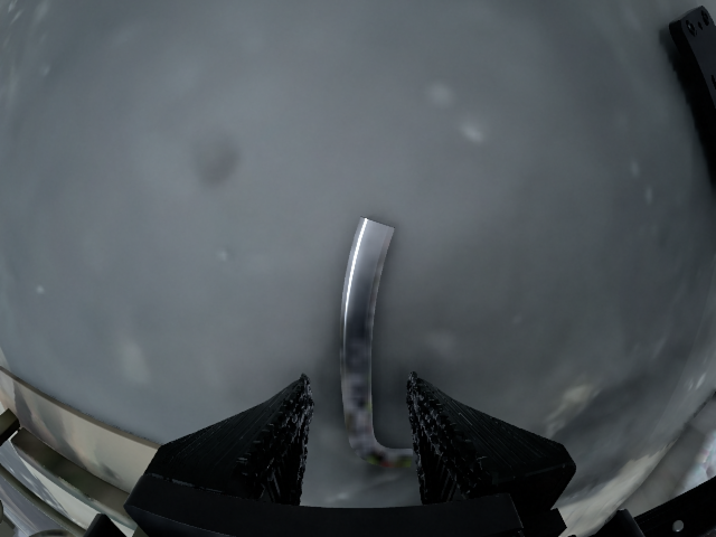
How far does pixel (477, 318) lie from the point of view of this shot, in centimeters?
12.6 cm

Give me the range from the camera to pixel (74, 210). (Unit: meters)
0.110 m

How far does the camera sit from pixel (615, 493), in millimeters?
191 mm

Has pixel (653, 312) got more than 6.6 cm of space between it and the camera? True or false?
true

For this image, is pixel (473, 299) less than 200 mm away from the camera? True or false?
true

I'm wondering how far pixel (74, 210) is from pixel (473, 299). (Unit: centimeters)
19.6 cm

